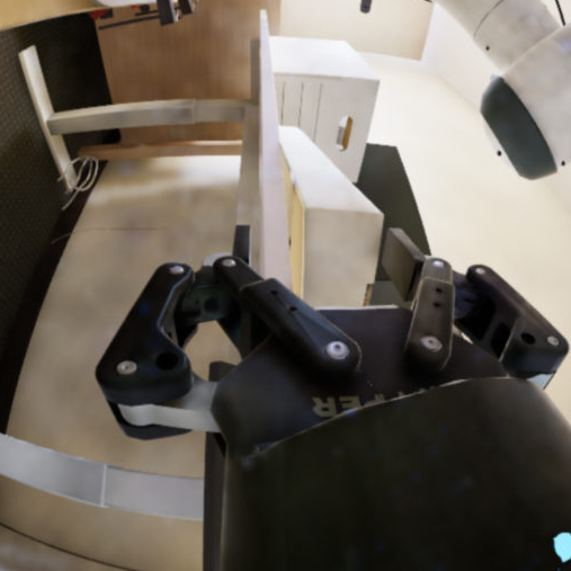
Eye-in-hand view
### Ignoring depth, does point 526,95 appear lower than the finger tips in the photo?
No

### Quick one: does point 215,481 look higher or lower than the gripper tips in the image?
Lower

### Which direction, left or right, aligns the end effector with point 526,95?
Right

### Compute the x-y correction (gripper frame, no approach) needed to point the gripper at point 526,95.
18.4 cm right, 9.9 cm up

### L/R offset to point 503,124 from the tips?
17.1 cm right

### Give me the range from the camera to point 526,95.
18.5 cm

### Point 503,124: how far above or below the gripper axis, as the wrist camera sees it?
7.1 cm up

